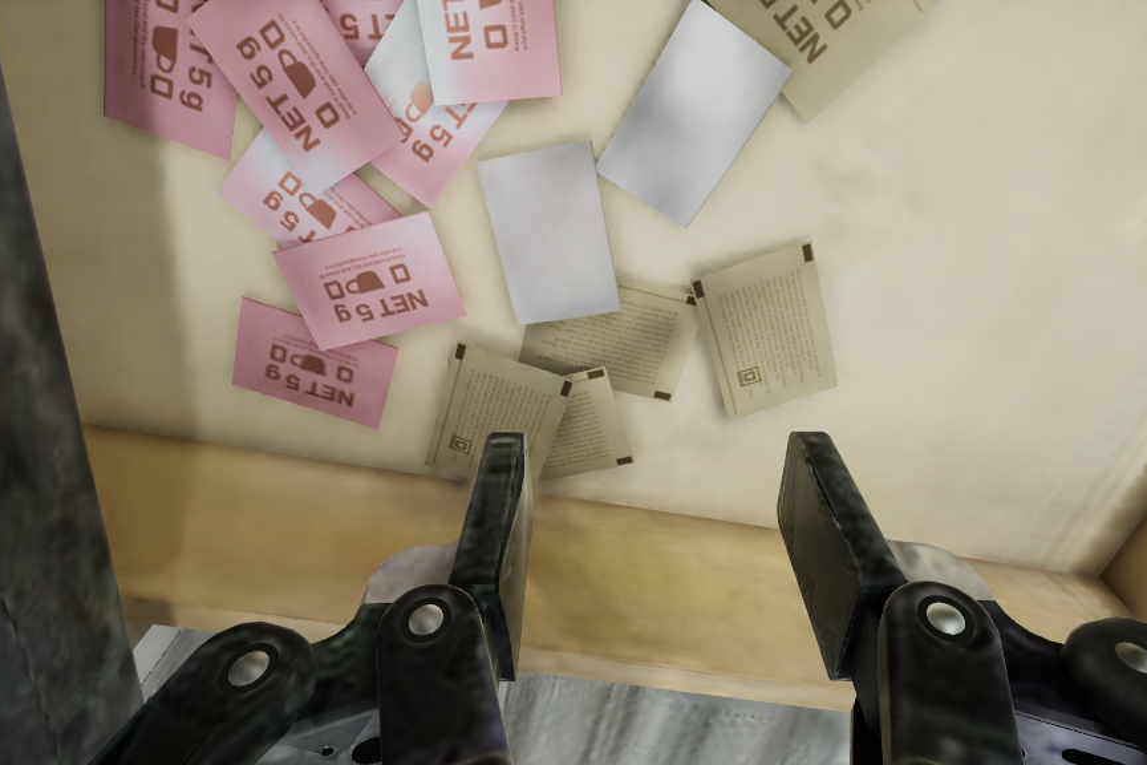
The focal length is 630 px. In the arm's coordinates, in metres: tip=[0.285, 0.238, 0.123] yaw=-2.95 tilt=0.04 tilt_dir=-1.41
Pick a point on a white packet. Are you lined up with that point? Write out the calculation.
White packet: pixel (558, 202)
Going straight down, the gripper lands at: (631, 269)
Offset right in the image ≈ -0.026 m
Offset up in the image ≈ 0.024 m
Image right, in the arm's axes = (cos(yaw), sin(yaw)) = (cos(-2.95), sin(-2.95)) = (-0.982, -0.190)
Image up, in the arm's axes = (-sin(yaw), cos(yaw)) = (0.190, -0.982)
Move = offset right * image right + offset up * image up = -0.026 * (-0.982, -0.190) + 0.024 * (0.190, -0.982) = (0.030, -0.019) m
Target = tip + move = (0.285, 0.238) + (0.030, -0.019) = (0.315, 0.219) m
Length of the move = sqrt(0.030^2 + (-0.019)^2) = 0.036 m
Lined up (within 0.02 m)? 0.036 >= 0.02, so no
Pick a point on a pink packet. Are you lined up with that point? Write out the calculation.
Pink packet: pixel (307, 68)
Going straight down, the gripper lands at: (631, 269)
Offset right in the image ≈ -0.099 m
Offset up in the image ≈ 0.065 m
Image right, in the arm's axes = (cos(yaw), sin(yaw)) = (cos(-2.95), sin(-2.95)) = (-0.982, -0.190)
Image up, in the arm's axes = (-sin(yaw), cos(yaw)) = (0.190, -0.982)
Move = offset right * image right + offset up * image up = -0.099 * (-0.982, -0.190) + 0.065 * (0.190, -0.982) = (0.110, -0.045) m
Target = tip + move = (0.285, 0.238) + (0.110, -0.045) = (0.395, 0.193) m
Length of the move = sqrt(0.110^2 + (-0.045)^2) = 0.119 m
Lined up (within 0.02 m)? 0.119 >= 0.02, so no
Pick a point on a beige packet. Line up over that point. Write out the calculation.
Beige packet: pixel (775, 330)
Going straight down, the gripper lands at: (631, 269)
Offset right in the image ≈ 0.053 m
Offset up in the image ≈ -0.022 m
Image right, in the arm's axes = (cos(yaw), sin(yaw)) = (cos(-2.95), sin(-2.95)) = (-0.982, -0.190)
Image up, in the arm's axes = (-sin(yaw), cos(yaw)) = (0.190, -0.982)
Move = offset right * image right + offset up * image up = 0.053 * (-0.982, -0.190) + (-0.022) * (0.190, -0.982) = (-0.056, 0.012) m
Target = tip + move = (0.285, 0.238) + (-0.056, 0.012) = (0.229, 0.250) m
Length of the move = sqrt((-0.056)^2 + 0.012^2) = 0.057 m
Lined up already (within 0.02 m)? 0.057 >= 0.02, so no
